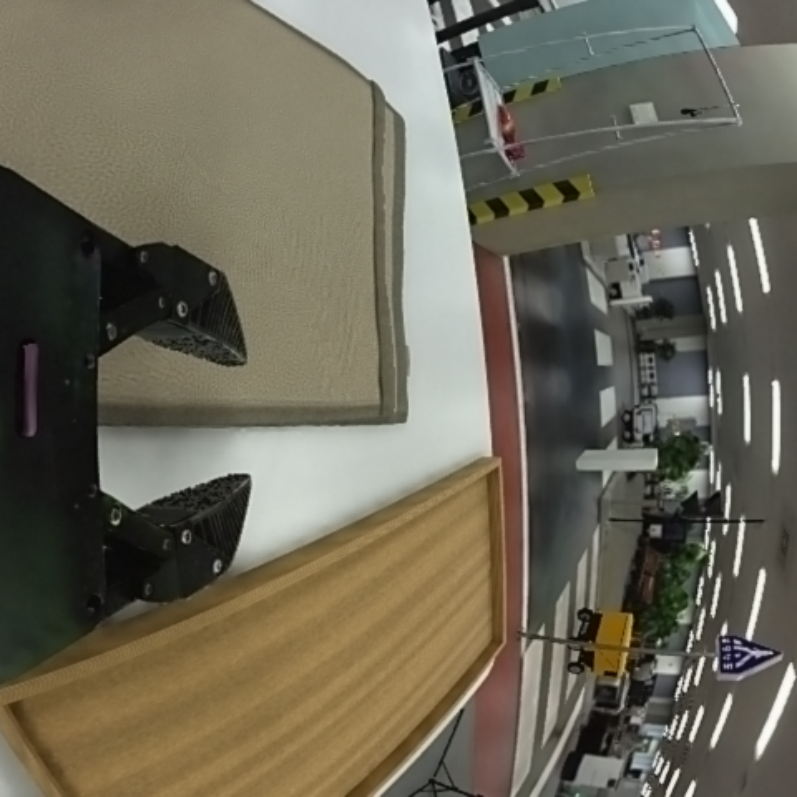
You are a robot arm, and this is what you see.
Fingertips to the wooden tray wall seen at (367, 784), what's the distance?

0.352 meters

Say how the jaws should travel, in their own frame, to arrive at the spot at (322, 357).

right: 0.016 meters / up: 0.041 meters / forward: 0.091 meters

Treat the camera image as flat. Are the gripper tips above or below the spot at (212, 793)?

above

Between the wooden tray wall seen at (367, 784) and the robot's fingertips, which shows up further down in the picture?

the wooden tray wall seen at (367, 784)

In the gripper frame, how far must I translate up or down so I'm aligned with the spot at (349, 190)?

up: 0.180 meters

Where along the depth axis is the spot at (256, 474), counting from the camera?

0.253 meters

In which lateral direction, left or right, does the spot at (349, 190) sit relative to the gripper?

right

